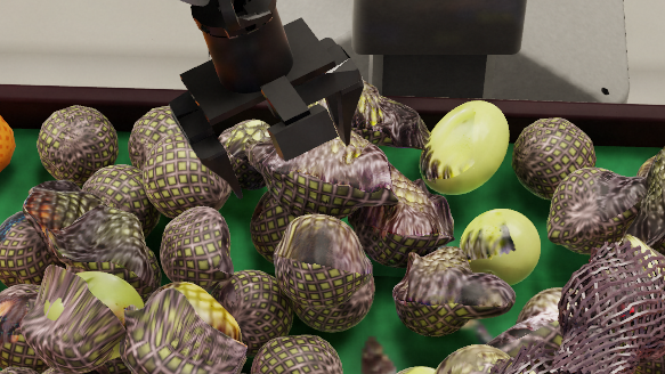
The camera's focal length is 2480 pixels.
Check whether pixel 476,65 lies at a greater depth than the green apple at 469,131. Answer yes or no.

yes

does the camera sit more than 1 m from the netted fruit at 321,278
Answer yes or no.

yes

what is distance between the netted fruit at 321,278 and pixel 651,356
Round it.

approximately 0.3 m

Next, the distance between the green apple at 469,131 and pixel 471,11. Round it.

approximately 0.3 m

